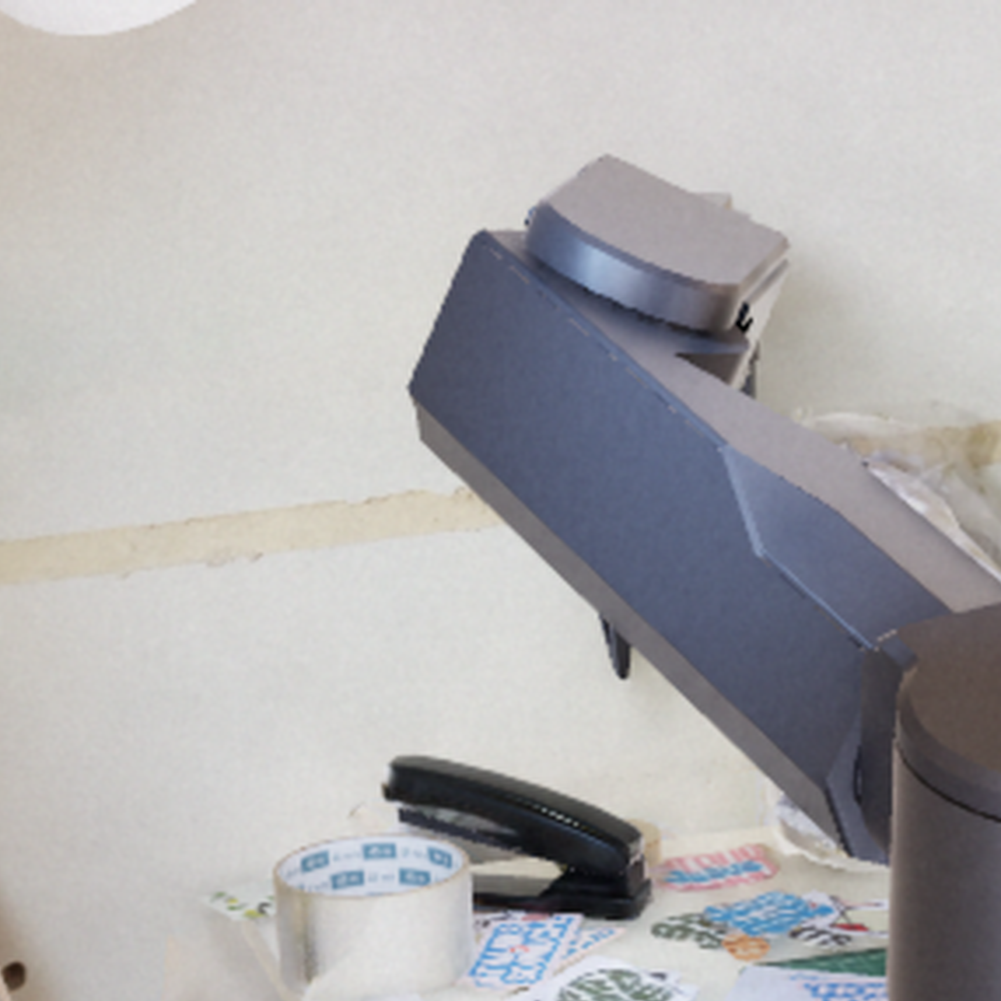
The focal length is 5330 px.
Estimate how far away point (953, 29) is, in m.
2.269
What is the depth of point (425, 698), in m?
2.319
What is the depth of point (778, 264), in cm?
197.3
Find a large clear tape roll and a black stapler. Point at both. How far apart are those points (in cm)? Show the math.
Large clear tape roll: at (351, 897), depth ≈ 215.8 cm
Black stapler: at (593, 880), depth ≈ 224.8 cm
Offset across the image ≈ 10.3 cm
Depth offset = 224.8 - 215.8 = 9.0 cm
Straight-line distance = √(offset across the image² + depth offset²) = √(10.3² + 9.0²) = 13.7 cm
